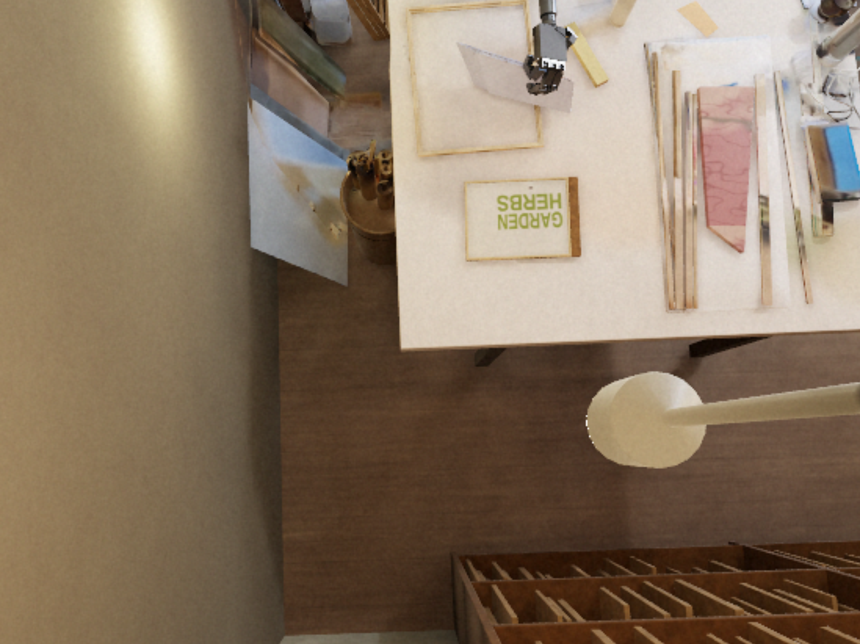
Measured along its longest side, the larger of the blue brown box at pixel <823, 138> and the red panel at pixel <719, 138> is the red panel.
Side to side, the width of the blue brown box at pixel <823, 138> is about fifteen centimetres.
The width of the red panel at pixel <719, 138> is fifteen centimetres.
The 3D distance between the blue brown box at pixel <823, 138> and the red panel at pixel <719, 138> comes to thirty-three centimetres.
